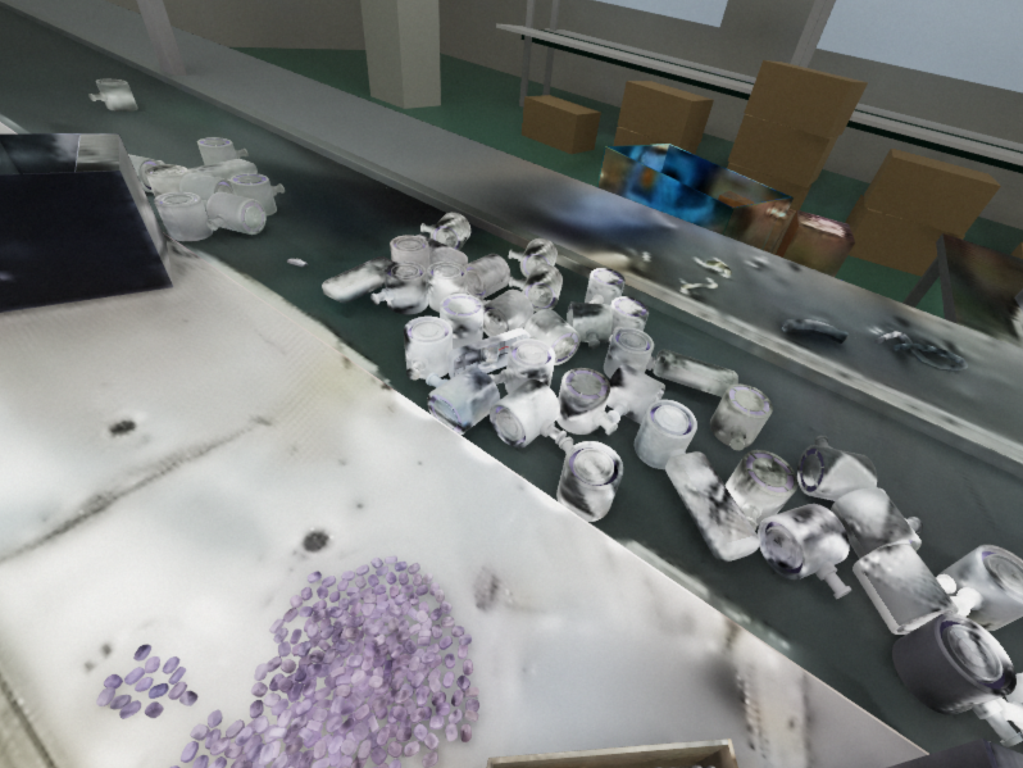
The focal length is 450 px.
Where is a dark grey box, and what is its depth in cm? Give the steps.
Pixel: (77, 187)
Opposite edges: (20, 133), (45, 306)
Span in the image = √((45 - 20)² + (306 - 133)²) = 175 px
Physical span ≈ 18.9 cm
Depth = focal length × physical span / span in the image = 450 × 18.9 / 175 = 48.6 cm
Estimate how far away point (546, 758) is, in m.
0.22
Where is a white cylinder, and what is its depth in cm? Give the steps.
Pixel: (627, 346)
Opposite edges: (607, 350), (735, 372)
Span in the image = √((735 - 607)² + (372 - 350)²) = 130 px
Physical span ≈ 16.0 cm
Depth = focal length × physical span / span in the image = 450 × 16.0 / 130 = 55.4 cm
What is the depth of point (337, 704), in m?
0.26
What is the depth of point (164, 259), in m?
0.54
